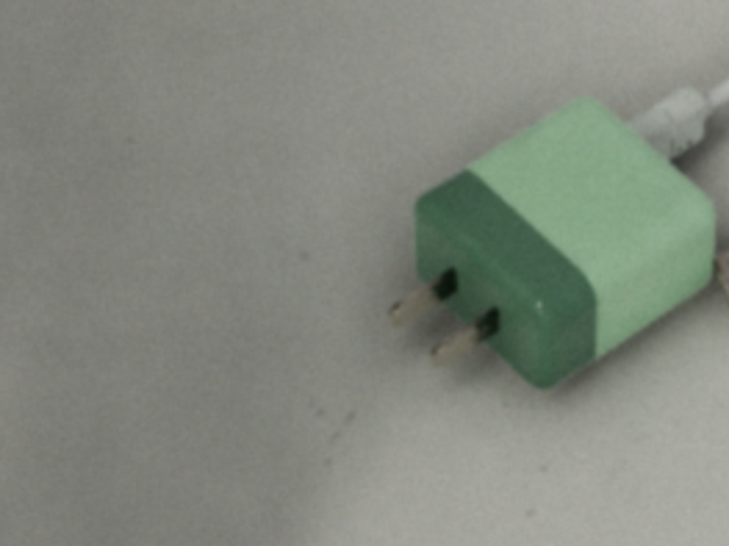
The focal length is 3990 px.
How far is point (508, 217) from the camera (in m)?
0.762
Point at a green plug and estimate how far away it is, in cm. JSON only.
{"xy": [558, 212], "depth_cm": 76.3}
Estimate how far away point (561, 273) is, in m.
0.754
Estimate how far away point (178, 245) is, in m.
0.790
